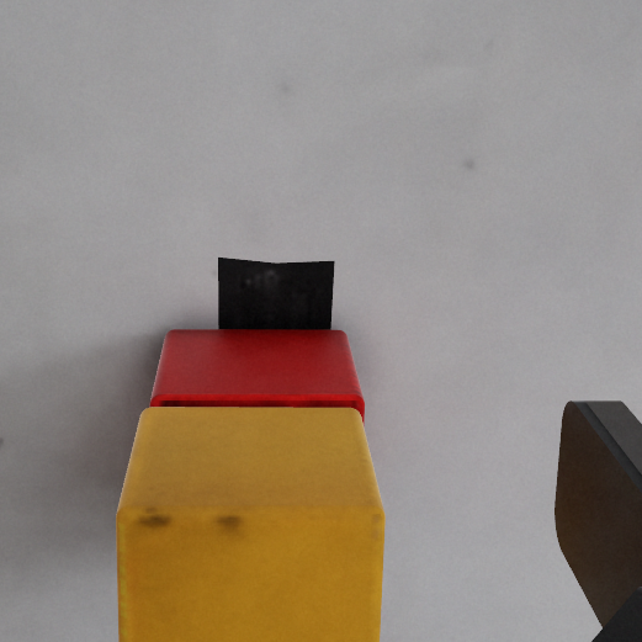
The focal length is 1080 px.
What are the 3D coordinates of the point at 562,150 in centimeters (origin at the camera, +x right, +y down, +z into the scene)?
(6.0, -4.3, 26.8)

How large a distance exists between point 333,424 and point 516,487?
0.302ft

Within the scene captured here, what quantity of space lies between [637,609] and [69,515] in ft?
0.74

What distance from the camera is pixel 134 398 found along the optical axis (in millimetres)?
282

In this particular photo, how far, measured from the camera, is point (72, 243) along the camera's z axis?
0.877ft

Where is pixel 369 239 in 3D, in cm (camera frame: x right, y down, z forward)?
(1.2, -2.1, 27.2)

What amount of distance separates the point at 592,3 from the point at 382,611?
0.17 meters

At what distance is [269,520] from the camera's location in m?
0.19

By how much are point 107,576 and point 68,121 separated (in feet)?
0.41

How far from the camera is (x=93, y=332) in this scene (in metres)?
0.28

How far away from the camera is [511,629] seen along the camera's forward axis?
0.31m

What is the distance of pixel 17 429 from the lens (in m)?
0.28

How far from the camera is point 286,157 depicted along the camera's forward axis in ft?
0.87

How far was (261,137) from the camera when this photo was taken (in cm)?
26.2

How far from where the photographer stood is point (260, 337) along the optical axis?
270 millimetres

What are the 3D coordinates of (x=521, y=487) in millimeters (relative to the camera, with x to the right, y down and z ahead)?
(54, 45, 297)

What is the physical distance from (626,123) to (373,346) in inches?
3.33
